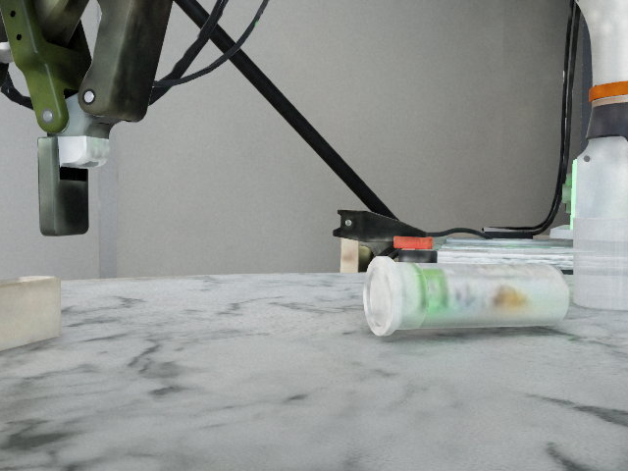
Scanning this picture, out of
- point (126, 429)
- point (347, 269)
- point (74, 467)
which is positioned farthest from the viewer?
point (347, 269)

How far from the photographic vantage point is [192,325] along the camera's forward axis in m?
0.336

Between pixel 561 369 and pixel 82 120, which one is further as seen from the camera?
pixel 82 120

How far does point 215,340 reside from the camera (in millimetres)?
299

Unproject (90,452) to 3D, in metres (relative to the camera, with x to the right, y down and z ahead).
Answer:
(-0.050, 0.049, 0.163)

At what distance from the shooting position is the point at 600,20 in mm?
721

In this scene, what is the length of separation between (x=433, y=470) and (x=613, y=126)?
0.636 metres

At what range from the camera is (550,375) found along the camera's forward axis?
0.237 metres

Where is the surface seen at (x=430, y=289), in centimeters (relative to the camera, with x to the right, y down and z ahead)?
(4.9, 2.3, 29.9)

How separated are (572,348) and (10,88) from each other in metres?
0.345

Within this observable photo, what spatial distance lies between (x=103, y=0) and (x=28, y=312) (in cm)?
12.4

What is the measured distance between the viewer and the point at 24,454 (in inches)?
6.37

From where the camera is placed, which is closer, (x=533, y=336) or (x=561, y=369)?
(x=561, y=369)

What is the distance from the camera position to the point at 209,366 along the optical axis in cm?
25.0

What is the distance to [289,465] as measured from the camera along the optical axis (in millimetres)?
155

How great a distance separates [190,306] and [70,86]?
0.520 ft

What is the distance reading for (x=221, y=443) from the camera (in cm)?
16.9

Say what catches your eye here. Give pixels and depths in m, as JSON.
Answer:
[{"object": "small white bottle", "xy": [543, 286], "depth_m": 0.316}, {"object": "small translucent measuring cup", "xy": [613, 274], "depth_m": 0.379}]
